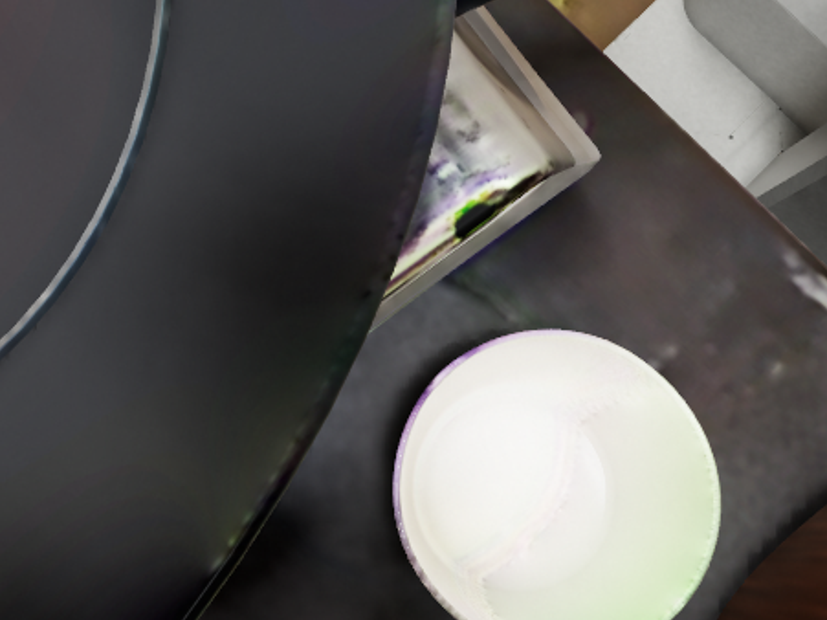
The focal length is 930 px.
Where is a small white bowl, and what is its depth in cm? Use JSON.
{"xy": [543, 455], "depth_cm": 37.0}
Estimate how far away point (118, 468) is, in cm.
16.5
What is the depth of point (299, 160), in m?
0.167
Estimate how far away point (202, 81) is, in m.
0.200
